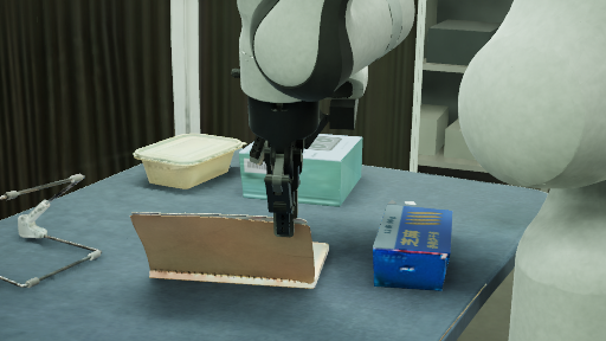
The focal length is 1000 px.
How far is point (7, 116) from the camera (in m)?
1.948
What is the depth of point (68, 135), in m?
2.046
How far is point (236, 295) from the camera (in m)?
1.205
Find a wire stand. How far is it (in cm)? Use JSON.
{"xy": [27, 232], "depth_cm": 138.2}
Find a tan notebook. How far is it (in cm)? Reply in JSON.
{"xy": [181, 236], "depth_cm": 117.3}
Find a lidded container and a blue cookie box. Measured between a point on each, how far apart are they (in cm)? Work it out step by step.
Lidded container: pixel (173, 150), depth ≈ 168.2 cm
Blue cookie box: pixel (412, 251), depth ≈ 122.9 cm
Gap across the image ≈ 37.5 cm
Depth gap = 168.2 - 122.9 = 45.3 cm
Total distance = √(gap across the image² + depth gap²) = √(37.5² + 45.3²) = 58.8 cm
